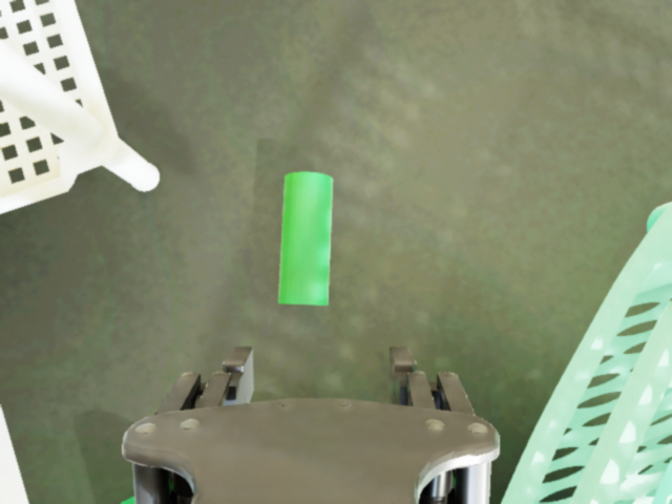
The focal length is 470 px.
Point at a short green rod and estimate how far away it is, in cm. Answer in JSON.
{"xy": [311, 286], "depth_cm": 27.5}
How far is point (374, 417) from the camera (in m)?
0.119
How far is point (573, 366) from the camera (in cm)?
25.0
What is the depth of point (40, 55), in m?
0.272
